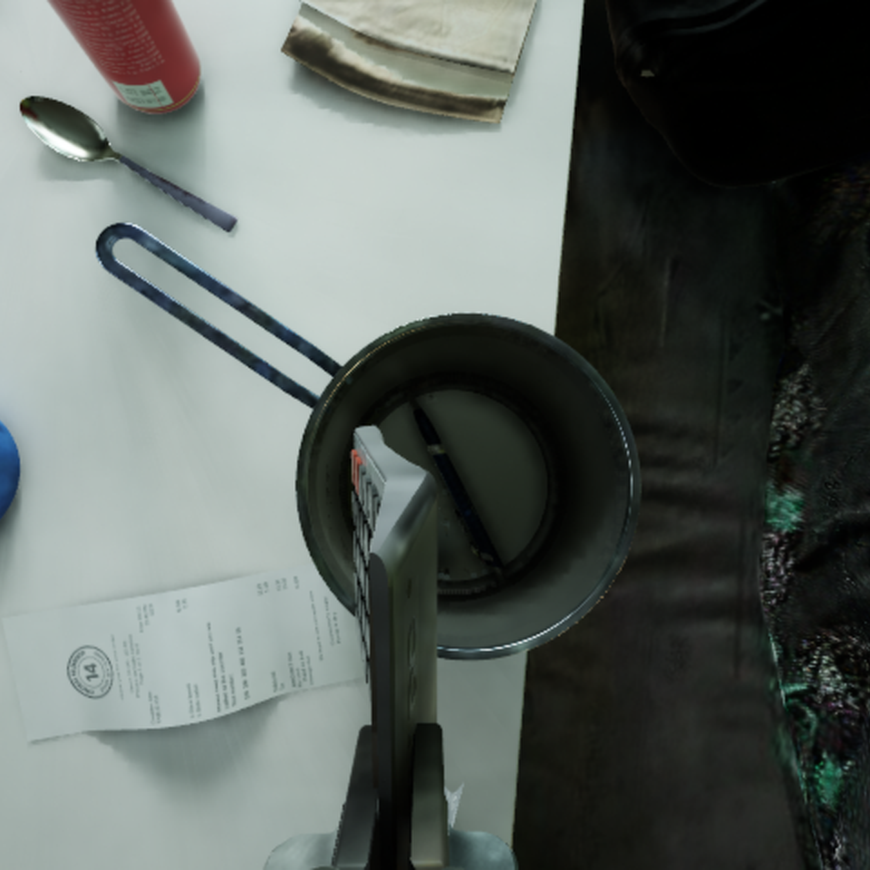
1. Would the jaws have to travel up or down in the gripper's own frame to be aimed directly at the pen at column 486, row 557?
For pointing at the pen at column 486, row 557, the required vertical shift in the tool frame is down.
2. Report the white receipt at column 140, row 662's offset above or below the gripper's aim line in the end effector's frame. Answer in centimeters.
The TCP, moving up or down in the gripper's frame to center on the white receipt at column 140, row 662, needs to go 9.8cm down.
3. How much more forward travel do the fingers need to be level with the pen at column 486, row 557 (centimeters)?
About 22.0cm.
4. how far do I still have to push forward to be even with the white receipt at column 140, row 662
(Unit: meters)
Approx. 0.195m.
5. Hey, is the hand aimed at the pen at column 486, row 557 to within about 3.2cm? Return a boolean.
False
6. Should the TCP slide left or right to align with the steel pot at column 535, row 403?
The answer is right.
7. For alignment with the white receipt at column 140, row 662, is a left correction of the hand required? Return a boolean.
True
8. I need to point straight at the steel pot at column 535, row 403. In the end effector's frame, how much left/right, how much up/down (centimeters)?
It's 7.8cm right and 6.0cm up in the gripper's frame.
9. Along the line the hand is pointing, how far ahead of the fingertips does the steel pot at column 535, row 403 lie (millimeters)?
247mm in the pointing direction.
